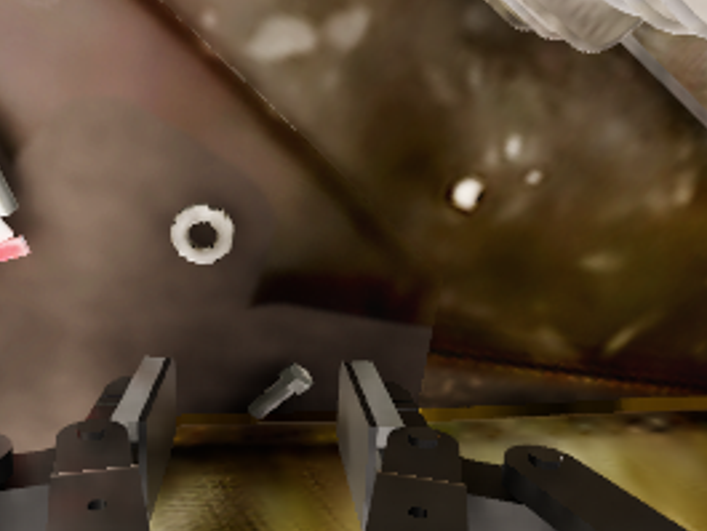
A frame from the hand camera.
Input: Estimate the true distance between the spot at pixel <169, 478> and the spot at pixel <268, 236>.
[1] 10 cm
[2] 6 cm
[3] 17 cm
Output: [2]
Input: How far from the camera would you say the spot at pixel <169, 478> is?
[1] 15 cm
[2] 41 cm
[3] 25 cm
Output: [1]
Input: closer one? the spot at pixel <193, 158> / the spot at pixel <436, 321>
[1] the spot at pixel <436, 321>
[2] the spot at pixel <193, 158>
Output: [2]
